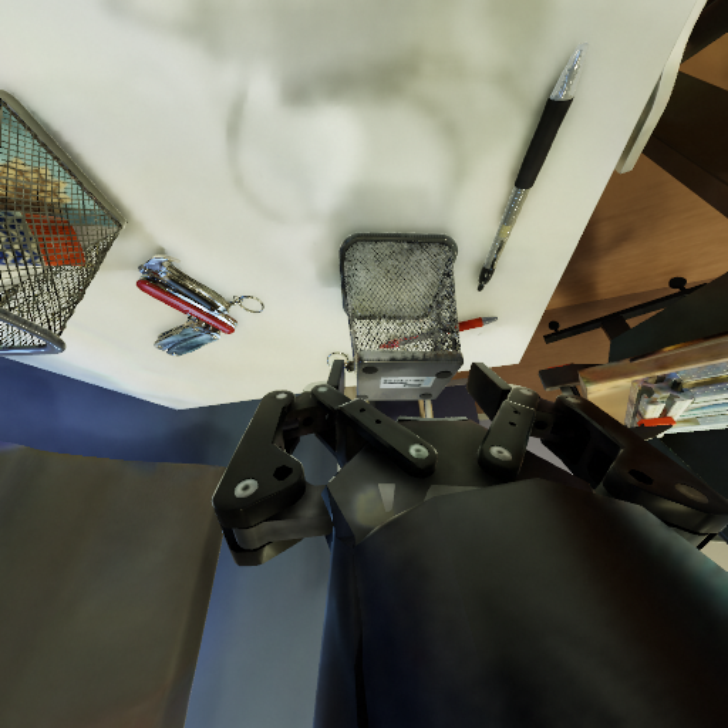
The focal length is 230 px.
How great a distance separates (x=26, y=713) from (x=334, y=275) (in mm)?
688

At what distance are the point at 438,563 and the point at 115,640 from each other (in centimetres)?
65.4

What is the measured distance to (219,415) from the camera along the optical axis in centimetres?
68.6

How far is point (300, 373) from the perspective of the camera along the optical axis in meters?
0.40

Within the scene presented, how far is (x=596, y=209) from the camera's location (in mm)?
849

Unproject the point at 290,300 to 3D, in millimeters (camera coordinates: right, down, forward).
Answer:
(-78, -68, 247)

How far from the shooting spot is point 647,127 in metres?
0.32

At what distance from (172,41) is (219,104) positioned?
2.2 cm

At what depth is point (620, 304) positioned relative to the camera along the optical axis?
1.27 meters

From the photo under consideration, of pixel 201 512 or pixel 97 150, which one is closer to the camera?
pixel 97 150

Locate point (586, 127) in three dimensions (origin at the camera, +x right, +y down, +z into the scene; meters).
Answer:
(0.125, -0.133, 0.130)

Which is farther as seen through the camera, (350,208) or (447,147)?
(350,208)

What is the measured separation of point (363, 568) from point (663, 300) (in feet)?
5.82

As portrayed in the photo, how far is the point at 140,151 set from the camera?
0.14m

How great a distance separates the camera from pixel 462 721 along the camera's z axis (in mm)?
21

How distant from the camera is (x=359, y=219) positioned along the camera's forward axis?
17.4 centimetres

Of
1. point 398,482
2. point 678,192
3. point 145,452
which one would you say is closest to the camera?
point 398,482
